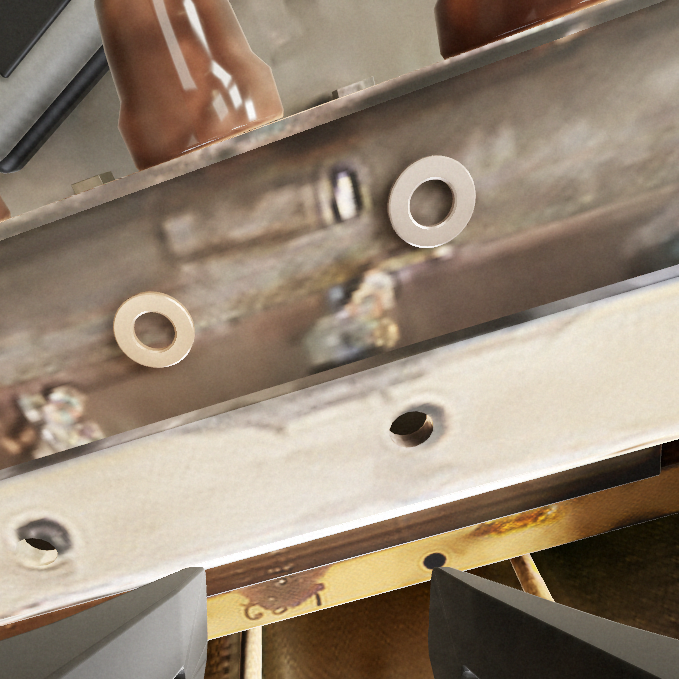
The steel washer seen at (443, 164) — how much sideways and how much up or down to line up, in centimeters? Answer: Move the gripper 3.4 cm to the right and 8.0 cm up.
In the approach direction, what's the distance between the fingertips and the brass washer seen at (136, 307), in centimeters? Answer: Approx. 7.4 cm.
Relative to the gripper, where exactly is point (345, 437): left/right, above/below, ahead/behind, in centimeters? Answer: I'd say 0.7 cm to the right, 1.6 cm up and 3.6 cm forward.
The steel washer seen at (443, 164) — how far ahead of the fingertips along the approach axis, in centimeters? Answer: About 6.6 cm along the axis.
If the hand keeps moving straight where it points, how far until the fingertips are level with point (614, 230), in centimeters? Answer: It's 7.7 cm.
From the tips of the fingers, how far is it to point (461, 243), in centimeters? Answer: The gap is 10.7 cm.
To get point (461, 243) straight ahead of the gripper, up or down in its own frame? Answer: For pointing at point (461, 243), the required vertical shift in the gripper frame is up.
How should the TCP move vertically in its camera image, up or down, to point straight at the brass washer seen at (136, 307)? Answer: Move up in the image.
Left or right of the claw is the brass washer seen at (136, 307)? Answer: Left!
